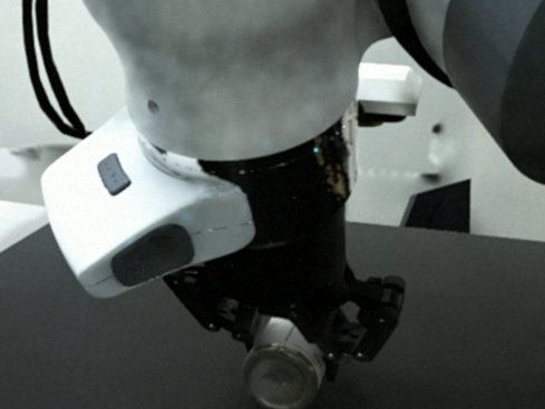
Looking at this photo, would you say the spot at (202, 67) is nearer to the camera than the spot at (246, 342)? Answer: yes
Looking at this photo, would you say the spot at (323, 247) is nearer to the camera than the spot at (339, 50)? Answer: no
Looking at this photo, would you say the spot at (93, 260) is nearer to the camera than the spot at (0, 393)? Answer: yes
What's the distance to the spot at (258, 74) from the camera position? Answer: It's 16.3cm away.
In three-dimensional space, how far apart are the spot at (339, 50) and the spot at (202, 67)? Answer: It comes to 4.8cm.
